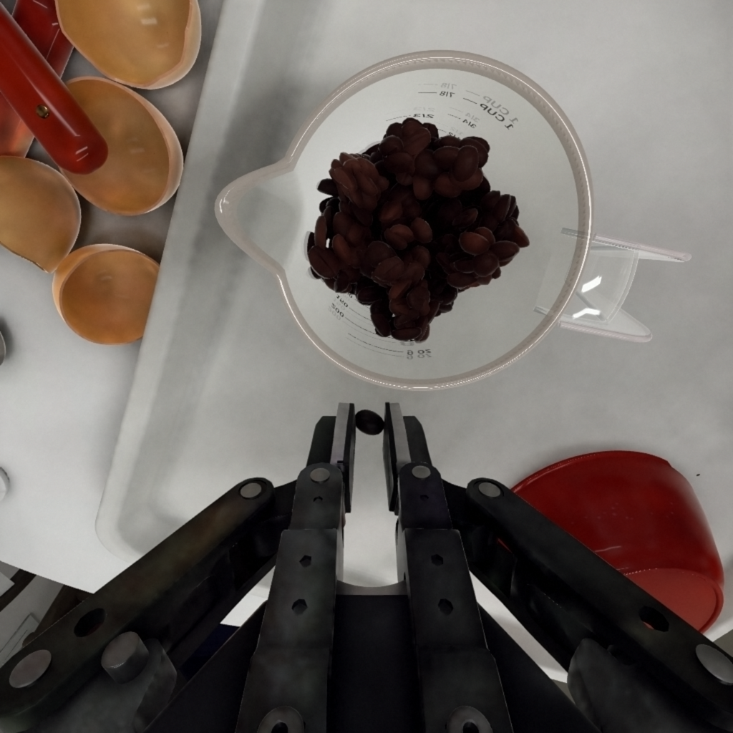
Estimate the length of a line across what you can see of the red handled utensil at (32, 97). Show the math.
True size ≈ 1.7 cm
Opposite edges: (15, 111), (59, 78)
Size in pixels = sqrt((59 - 15)^2 + (111 - 78)^2) = 55 px
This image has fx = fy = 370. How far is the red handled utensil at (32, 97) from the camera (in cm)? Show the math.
Distance = focal length * true size / size in pixels = 370 * 1.7 / 55 = 11.4 cm
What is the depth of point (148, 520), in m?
0.243
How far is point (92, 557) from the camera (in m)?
0.280
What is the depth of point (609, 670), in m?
0.067
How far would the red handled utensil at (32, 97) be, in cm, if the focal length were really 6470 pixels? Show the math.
Distance = focal length * true size / size in pixels = 6470 * 1.7 / 55 = 200.0 cm
